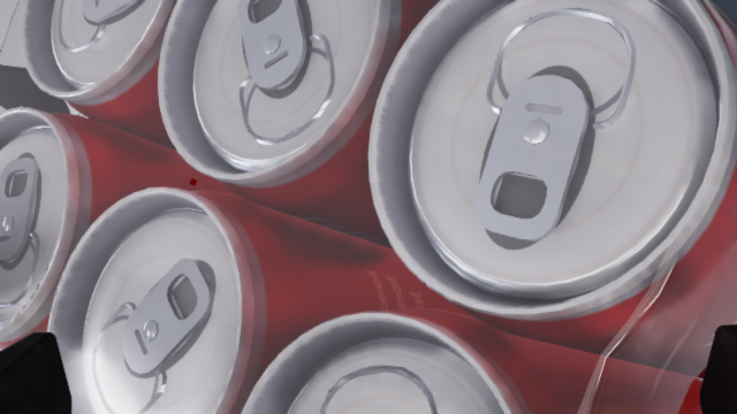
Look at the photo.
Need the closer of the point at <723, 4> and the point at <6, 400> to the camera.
The point at <6, 400>.

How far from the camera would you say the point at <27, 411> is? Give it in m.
0.105 metres.

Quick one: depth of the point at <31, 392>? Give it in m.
0.106 metres.

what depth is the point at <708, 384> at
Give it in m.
0.117 metres.

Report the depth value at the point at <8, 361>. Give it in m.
0.102 metres.

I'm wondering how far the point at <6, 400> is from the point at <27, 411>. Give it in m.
0.006 metres.

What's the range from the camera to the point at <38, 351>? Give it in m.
0.109 metres.

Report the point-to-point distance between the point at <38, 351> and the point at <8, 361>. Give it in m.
0.007 metres.

